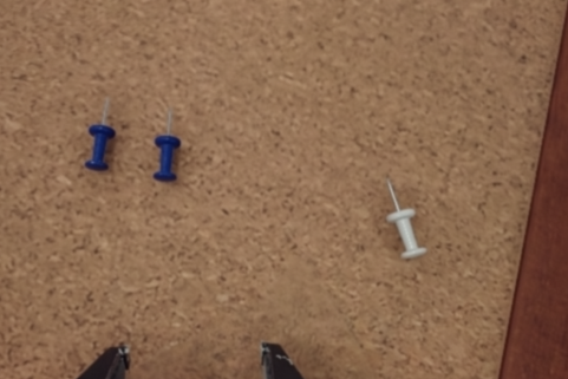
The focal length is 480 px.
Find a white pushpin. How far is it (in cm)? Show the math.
Pixel: (409, 235)
Endpoints: (387, 182), (416, 256)
Apparent size = √((416 − 387)² + (256 − 182)²) = 79 px
Physical size ≈ 2.2 cm
Distance = focal length × physical size / apparent size = 480 × 2.2 / 79 = 13.4 cm
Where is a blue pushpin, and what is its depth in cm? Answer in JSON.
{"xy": [170, 144], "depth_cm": 14.0}
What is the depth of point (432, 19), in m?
0.164
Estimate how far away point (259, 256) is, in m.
0.134
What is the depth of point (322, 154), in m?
0.145
